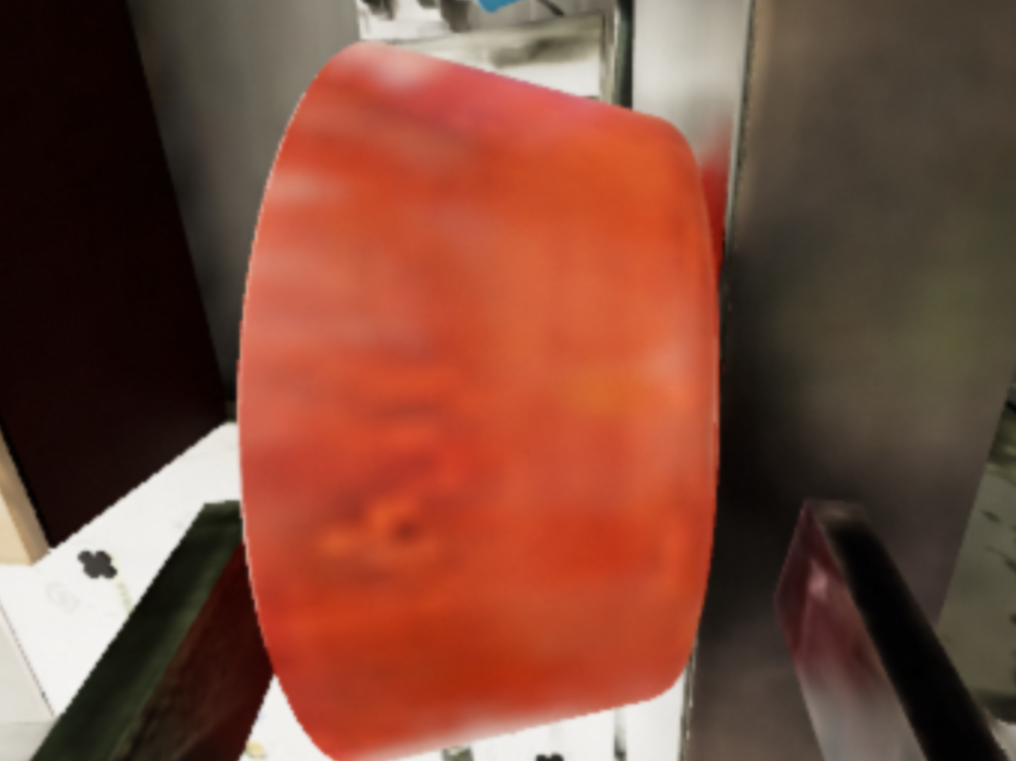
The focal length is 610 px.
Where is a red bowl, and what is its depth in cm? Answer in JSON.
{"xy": [499, 253], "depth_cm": 6.4}
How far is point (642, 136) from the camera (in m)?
0.079
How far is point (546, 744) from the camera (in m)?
1.210
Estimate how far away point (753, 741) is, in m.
0.110
